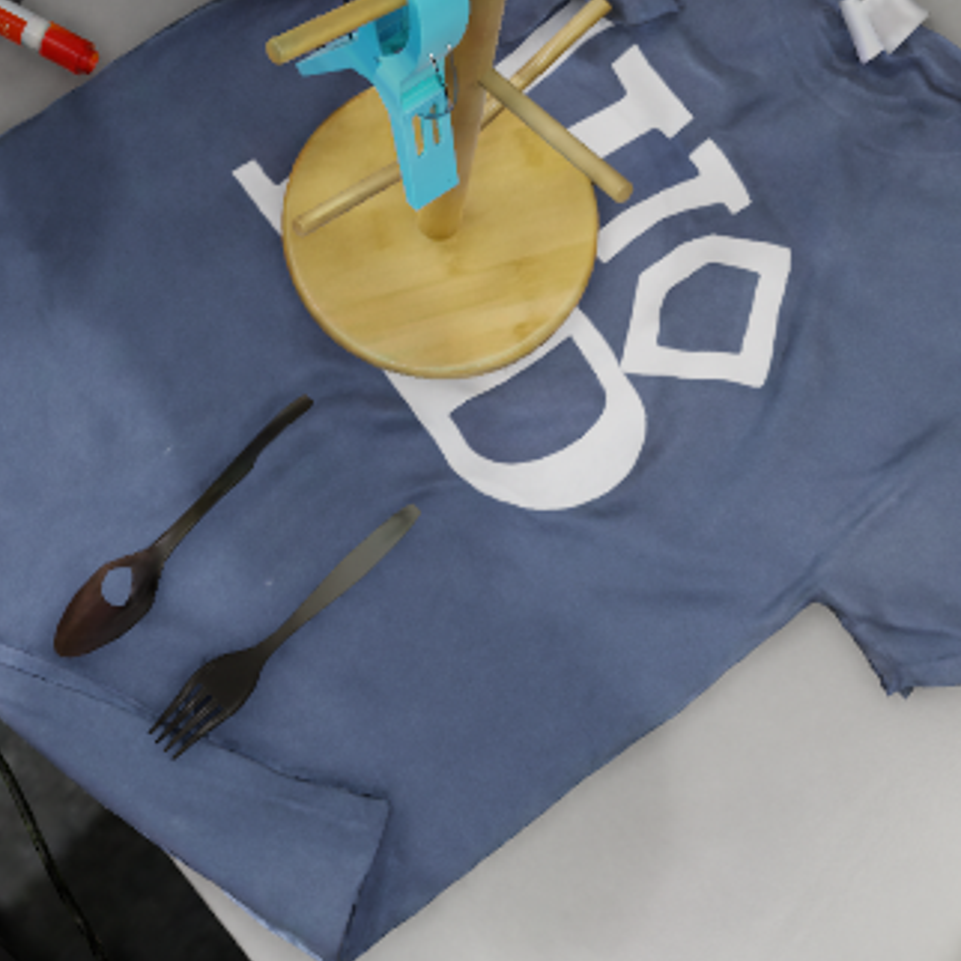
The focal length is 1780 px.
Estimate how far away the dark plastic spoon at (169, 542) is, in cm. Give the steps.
Physical span ≈ 18.0 cm
Edge pixels: (59, 653), (312, 400)
Span in the image = √((312 − 59)² + (653 − 400)²) = 358 px
Distance from the camera = focal length × physical span / span in the image = 1780 × 18.0 / 358 = 89.5 cm
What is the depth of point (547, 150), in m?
0.928
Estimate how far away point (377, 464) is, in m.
0.908
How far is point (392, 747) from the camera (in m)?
0.882
